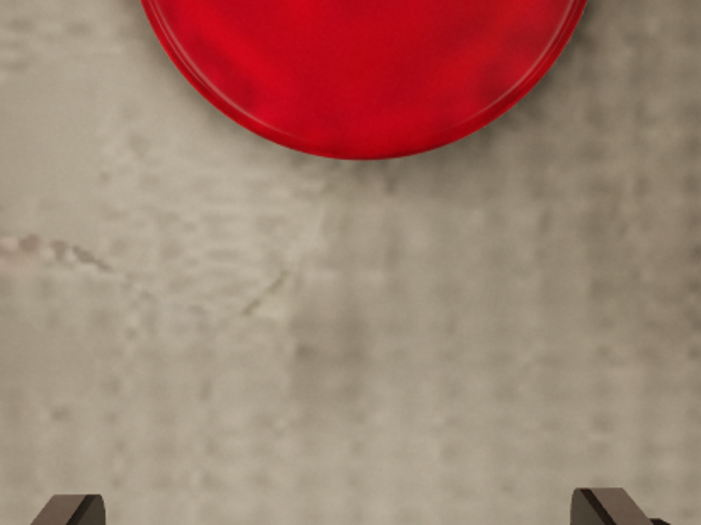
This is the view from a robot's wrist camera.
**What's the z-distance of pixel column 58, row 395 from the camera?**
21.7 cm

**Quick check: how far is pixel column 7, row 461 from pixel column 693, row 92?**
17.8 cm

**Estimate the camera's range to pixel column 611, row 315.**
21.6 cm

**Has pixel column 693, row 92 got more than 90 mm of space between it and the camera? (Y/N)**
Y

